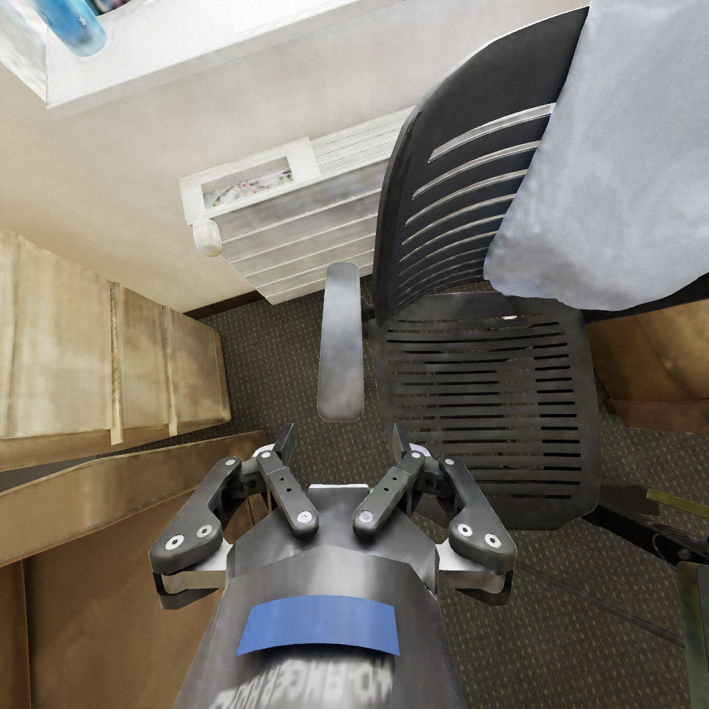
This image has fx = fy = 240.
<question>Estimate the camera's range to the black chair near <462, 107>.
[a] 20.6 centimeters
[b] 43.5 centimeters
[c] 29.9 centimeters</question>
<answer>[a] 20.6 centimeters</answer>
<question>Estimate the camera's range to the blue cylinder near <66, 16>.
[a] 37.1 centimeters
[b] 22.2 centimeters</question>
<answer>[a] 37.1 centimeters</answer>
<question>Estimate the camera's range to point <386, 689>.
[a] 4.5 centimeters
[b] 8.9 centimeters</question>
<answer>[a] 4.5 centimeters</answer>
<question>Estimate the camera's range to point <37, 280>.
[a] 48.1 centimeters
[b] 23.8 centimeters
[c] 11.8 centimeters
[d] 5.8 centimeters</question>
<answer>[a] 48.1 centimeters</answer>
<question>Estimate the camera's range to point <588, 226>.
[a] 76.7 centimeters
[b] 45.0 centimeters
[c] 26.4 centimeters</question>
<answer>[c] 26.4 centimeters</answer>
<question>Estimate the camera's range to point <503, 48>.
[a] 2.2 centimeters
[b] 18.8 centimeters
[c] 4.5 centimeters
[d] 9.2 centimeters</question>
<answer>[b] 18.8 centimeters</answer>
